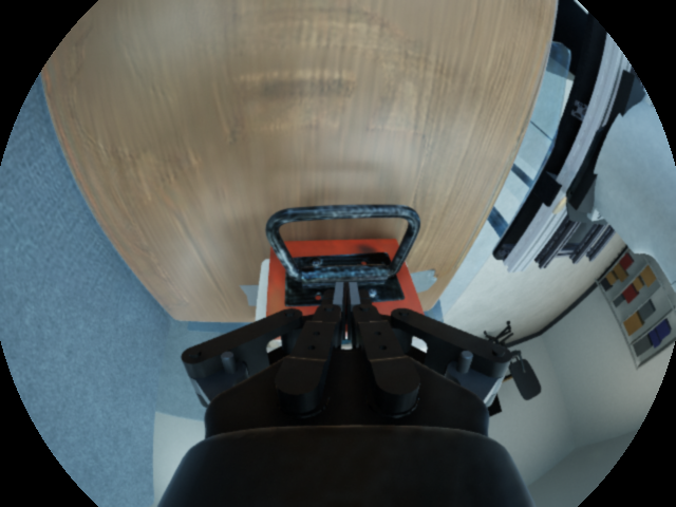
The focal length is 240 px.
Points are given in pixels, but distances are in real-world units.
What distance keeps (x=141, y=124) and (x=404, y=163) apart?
0.189 meters

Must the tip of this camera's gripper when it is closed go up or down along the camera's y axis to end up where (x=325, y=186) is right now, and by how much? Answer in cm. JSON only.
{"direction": "up", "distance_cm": 7.8}

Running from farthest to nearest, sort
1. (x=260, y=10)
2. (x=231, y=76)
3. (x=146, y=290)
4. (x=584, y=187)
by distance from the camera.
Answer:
(x=146, y=290) → (x=584, y=187) → (x=231, y=76) → (x=260, y=10)

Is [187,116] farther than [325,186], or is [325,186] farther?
[325,186]

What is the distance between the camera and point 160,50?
76 millimetres

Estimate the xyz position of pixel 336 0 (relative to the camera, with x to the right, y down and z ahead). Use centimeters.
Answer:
(-0.1, -13.3, 7.6)

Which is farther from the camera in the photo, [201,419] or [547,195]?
[201,419]

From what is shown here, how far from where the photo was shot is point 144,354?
222 mm

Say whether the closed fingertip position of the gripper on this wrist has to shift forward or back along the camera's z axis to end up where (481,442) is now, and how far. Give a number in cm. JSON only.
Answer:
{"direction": "back", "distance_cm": 12.9}

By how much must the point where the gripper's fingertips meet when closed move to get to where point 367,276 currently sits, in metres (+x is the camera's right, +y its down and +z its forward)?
(0.015, -0.013, 0.019)

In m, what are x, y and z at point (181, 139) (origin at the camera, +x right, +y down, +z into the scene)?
(-0.104, -0.076, 0.124)

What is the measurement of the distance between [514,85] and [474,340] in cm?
17.4

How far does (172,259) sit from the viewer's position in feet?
0.671

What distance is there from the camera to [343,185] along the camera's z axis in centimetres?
17.0

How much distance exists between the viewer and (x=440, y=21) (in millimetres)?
84

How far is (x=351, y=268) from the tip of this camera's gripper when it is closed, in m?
0.028

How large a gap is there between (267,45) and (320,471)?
0.524ft

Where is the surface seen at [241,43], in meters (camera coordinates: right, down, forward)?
(-0.053, -0.115, 0.088)

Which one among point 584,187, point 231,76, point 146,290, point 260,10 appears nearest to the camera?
point 260,10

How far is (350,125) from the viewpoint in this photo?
0.136 meters

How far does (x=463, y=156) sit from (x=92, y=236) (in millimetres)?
351

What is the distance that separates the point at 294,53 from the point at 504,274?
2.059 meters

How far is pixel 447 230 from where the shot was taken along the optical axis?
216 millimetres

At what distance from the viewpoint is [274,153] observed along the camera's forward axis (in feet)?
0.475

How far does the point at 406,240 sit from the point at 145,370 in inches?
13.48

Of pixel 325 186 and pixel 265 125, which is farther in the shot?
pixel 325 186

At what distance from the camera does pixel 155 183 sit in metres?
0.142
